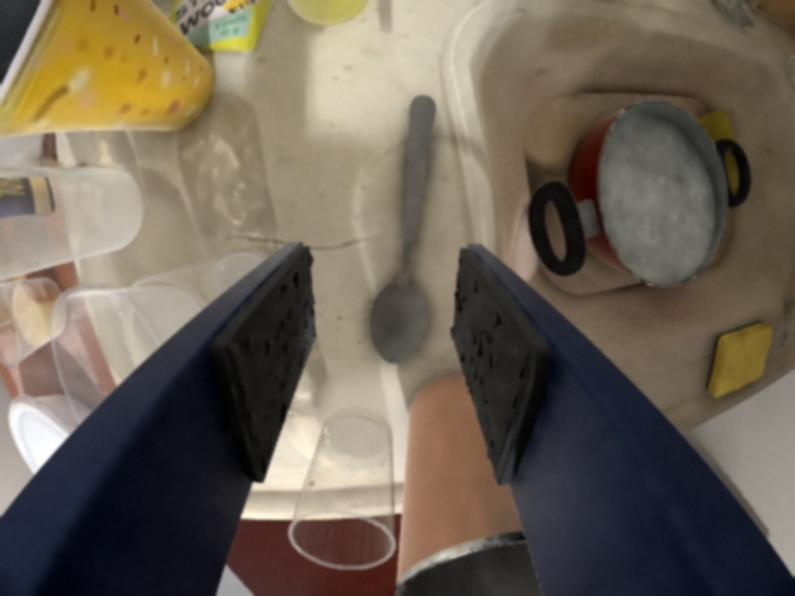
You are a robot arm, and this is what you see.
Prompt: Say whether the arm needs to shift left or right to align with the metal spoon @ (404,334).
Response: Right for the metal spoon @ (404,334).

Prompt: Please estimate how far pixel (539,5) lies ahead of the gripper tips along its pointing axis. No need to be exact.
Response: Around 0.18 m forward.

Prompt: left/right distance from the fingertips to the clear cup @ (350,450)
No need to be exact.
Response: Probably 0.03 m left.

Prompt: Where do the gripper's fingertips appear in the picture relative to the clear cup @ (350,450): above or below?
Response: The gripper's fingertips appear above the clear cup @ (350,450) in the picture.

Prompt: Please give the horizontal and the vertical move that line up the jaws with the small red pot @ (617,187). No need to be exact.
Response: I'd say 0.21 m right and 0.03 m up.

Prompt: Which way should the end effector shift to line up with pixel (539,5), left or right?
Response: My answer: right.

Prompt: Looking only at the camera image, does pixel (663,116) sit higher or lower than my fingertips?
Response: In the camera image, pixel (663,116) appears higher than the fingertips.

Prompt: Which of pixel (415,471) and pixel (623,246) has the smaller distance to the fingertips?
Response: Should be pixel (415,471).

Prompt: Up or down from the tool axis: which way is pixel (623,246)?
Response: You'd move down.

